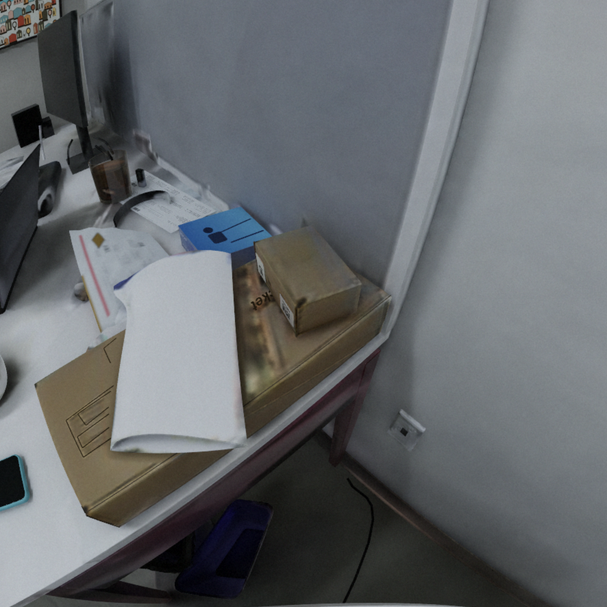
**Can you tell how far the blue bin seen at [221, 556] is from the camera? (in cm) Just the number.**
78.2

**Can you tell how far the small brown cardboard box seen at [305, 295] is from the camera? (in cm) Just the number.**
37.7

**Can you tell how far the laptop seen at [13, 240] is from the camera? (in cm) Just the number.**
50.2

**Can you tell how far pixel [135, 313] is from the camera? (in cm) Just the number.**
40.8

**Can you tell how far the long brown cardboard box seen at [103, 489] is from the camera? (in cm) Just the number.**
26.0

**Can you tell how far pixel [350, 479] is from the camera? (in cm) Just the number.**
102.6

